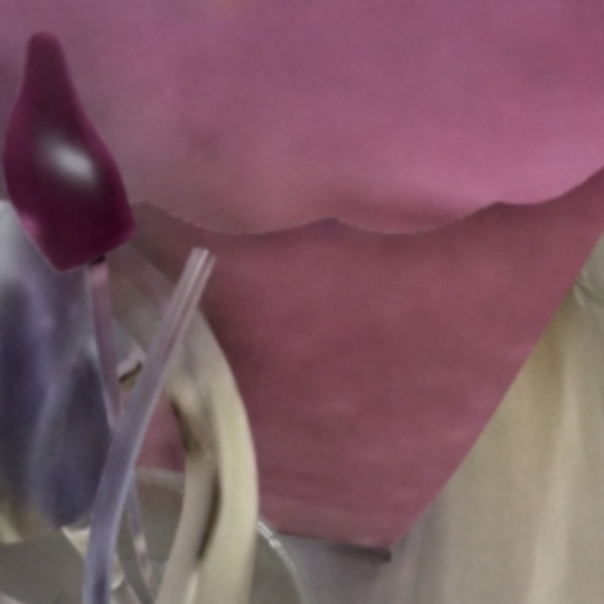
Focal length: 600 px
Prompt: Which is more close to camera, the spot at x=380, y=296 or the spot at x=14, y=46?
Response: Looks like the spot at x=14, y=46.

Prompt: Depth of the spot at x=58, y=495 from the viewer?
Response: I'd say 3.1in.

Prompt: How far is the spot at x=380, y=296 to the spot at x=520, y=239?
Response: It comes to 1.1in.

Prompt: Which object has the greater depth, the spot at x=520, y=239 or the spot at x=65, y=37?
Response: I'd go with the spot at x=520, y=239.

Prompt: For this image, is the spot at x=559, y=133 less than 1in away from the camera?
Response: no

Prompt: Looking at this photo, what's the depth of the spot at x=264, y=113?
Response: Estimated at 3.2in.

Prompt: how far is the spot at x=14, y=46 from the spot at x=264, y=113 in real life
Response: I get 1.6in.

